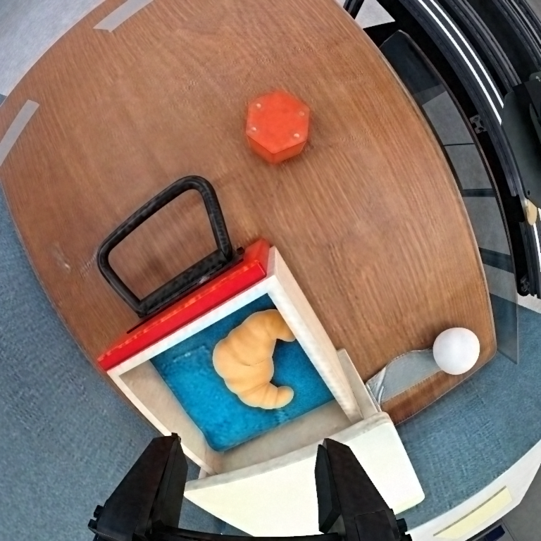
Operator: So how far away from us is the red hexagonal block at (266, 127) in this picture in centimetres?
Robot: Close to 14.6 centimetres.
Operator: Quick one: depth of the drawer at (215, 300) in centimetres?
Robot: It's about 11.9 centimetres away.
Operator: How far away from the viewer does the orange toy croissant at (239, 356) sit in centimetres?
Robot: Its depth is about 14.5 centimetres.
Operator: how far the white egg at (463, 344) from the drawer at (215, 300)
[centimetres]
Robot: Close to 21.3 centimetres.
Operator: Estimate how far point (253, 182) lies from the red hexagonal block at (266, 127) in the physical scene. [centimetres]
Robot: About 5.1 centimetres apart.
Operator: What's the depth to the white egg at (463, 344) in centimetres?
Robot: I'd say 18.5 centimetres.
